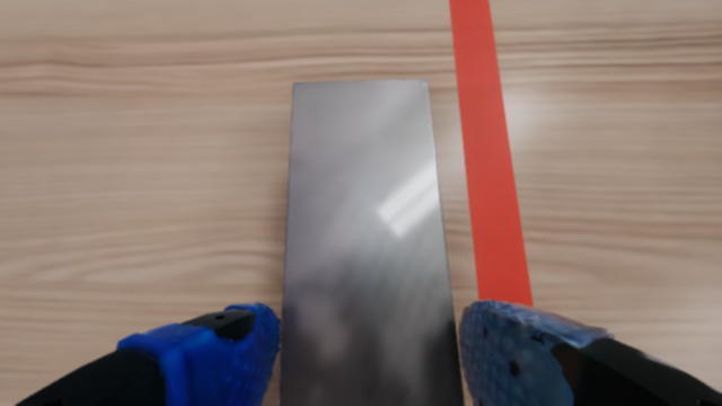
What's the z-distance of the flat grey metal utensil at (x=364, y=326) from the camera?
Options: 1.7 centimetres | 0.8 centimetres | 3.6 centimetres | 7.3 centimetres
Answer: 7.3 centimetres
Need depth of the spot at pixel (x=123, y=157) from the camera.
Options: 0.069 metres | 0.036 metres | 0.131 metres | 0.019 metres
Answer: 0.131 metres
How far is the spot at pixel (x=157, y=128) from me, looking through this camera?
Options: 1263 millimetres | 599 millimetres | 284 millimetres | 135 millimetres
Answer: 135 millimetres
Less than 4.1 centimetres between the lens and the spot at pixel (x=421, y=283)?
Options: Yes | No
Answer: No
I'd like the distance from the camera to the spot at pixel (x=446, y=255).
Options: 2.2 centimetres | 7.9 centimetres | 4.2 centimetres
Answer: 7.9 centimetres
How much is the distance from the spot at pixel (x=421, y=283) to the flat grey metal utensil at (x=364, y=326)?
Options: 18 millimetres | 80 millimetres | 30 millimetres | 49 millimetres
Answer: 18 millimetres
